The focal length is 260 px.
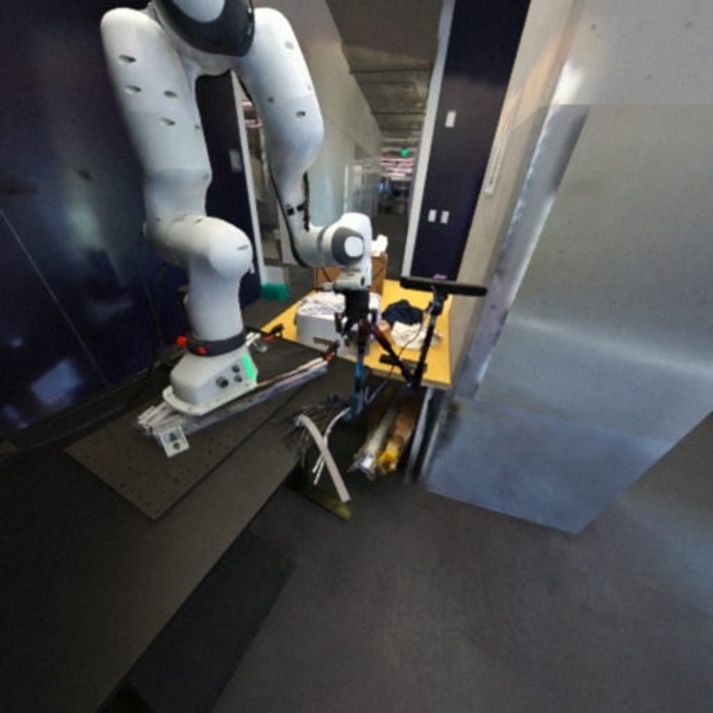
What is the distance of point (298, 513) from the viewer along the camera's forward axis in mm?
1278

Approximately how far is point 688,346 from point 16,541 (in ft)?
5.165

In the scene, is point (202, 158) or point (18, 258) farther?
point (18, 258)

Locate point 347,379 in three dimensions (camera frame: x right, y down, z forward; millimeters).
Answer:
(-29, 74, 840)

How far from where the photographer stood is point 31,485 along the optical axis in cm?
49.9

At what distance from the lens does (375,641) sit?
930 mm

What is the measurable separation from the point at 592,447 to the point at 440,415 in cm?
56.3

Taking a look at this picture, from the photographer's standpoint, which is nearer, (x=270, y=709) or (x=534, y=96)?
(x=534, y=96)

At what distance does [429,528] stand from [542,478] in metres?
0.560

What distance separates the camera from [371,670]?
2.864 ft

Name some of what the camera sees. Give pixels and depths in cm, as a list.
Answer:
- dark cloth [411, 318]: 128.0 cm

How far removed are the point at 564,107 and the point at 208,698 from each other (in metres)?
1.779

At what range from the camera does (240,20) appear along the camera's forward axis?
0.347m

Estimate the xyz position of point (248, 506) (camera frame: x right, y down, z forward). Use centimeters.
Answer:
(-20.4, 28.3, 49.2)

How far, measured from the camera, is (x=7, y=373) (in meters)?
1.397

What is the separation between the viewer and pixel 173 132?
15.77 inches

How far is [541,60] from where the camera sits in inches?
26.24

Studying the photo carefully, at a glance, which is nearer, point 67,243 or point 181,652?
point 181,652
